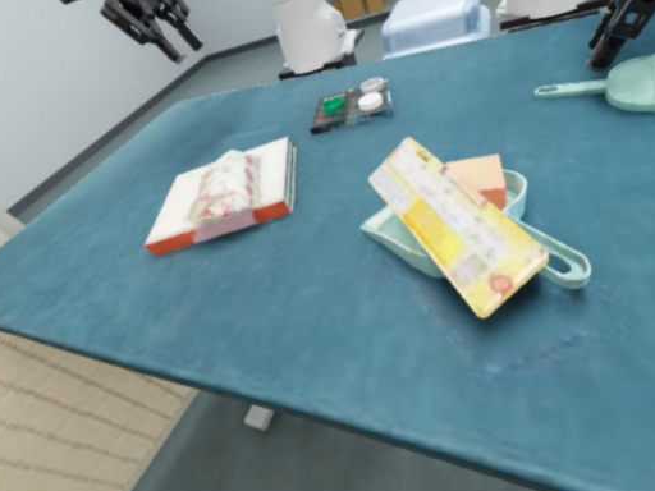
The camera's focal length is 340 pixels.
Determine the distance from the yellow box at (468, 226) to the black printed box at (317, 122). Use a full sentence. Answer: Going straight from the yellow box at (468, 226) to the black printed box at (317, 122) covers 15.6 inches.
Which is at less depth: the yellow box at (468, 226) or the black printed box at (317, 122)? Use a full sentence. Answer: Of the yellow box at (468, 226) and the black printed box at (317, 122), the lower depth value goes to the yellow box.
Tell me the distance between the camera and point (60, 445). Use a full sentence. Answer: The photo places point (60, 445) at a depth of 34.4 inches.
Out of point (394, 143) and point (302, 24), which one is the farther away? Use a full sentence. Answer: As for point (394, 143) and point (302, 24), the farther away is point (302, 24).
